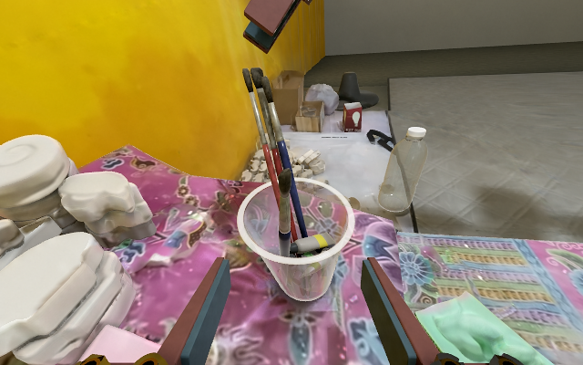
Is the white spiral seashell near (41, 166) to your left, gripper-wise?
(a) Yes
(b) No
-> a
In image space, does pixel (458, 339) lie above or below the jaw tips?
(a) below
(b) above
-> a
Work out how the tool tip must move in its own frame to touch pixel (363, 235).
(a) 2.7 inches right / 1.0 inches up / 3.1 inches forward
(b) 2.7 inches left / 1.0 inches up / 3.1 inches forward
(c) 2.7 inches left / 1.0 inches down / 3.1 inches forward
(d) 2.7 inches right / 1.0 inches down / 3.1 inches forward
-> d
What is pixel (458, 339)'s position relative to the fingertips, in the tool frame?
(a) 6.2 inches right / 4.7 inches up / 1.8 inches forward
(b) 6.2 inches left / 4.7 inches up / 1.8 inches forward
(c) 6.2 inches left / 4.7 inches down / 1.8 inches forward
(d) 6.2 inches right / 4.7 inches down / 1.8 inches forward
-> d
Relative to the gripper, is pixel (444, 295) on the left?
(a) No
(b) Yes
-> a
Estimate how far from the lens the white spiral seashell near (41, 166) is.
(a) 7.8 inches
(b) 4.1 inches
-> a
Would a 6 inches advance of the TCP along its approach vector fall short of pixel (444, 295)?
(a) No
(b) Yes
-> a
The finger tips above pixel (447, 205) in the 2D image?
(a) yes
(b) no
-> b
